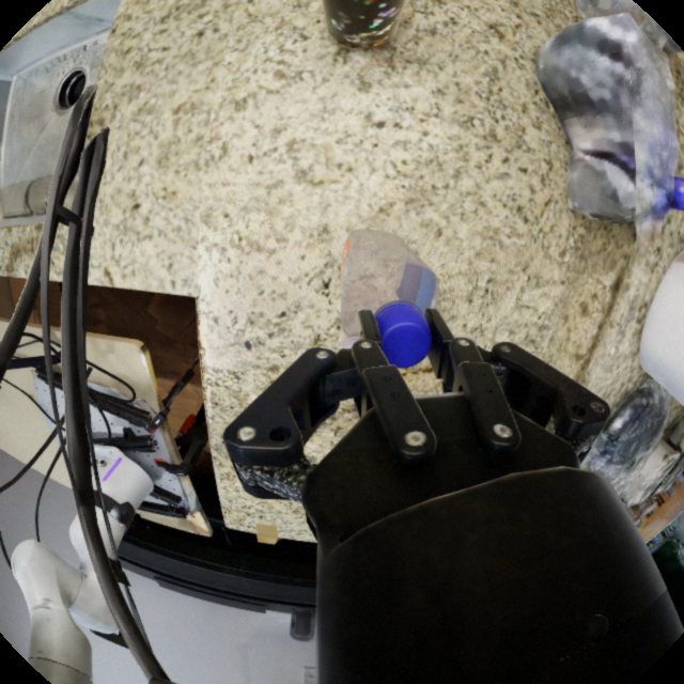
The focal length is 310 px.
farther from camera: the blue capped water bottle at [374, 262] or point [560, 249]? Answer in a sentence.

Of the blue capped water bottle at [374, 262] and point [560, 249], the one with the larger depth is point [560, 249].

Give me the depth of point [348, 43]. Tell me briefly.

The camera is separated from point [348, 43] by 20.7 cm.

Point [632, 219] is how far from the camera? Tell me briefly.

The distance between the lens and point [632, 219] is 18.4 cm.

What's the depth to point [406, 83]? Tell me briefly.

Point [406, 83] sits 23.7 cm from the camera.

